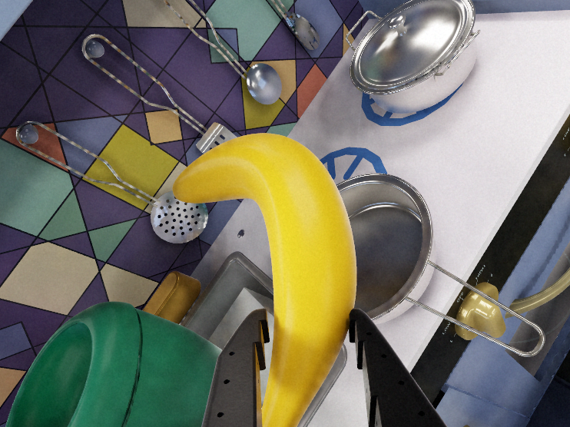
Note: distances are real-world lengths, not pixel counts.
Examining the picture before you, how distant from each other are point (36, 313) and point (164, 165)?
5.91 inches

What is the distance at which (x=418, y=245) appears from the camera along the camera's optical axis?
0.230 m

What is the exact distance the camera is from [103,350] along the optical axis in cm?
19.7

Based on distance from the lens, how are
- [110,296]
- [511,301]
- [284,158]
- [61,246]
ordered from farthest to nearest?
[110,296]
[61,246]
[511,301]
[284,158]

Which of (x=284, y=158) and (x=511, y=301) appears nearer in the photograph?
(x=284, y=158)

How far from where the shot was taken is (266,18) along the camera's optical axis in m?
0.327

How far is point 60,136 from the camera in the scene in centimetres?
27.1

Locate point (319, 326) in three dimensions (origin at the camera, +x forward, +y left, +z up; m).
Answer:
(0.123, -0.012, -0.037)

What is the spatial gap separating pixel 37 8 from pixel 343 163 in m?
0.227

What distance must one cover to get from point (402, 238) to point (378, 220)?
2.5 cm

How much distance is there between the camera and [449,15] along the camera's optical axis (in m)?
0.255

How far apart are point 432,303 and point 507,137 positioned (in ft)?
0.380

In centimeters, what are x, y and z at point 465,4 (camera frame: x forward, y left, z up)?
(25.3, -12.8, 14.8)

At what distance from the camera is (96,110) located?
284 millimetres

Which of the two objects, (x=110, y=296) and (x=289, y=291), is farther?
(x=110, y=296)

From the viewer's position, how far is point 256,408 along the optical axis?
0.329 ft

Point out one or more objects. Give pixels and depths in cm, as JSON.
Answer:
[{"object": "ripe banana", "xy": [321, 290], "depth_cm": 12.5}, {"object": "silver slotted spatula", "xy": [203, 143], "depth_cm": 32.4}, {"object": "silver pot lid", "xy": [415, 36], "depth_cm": 26.1}, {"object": "silver open pan", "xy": [405, 268], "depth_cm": 22.8}, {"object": "silver utensil", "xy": [296, 20], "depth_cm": 32.9}]

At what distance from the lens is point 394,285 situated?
0.749ft
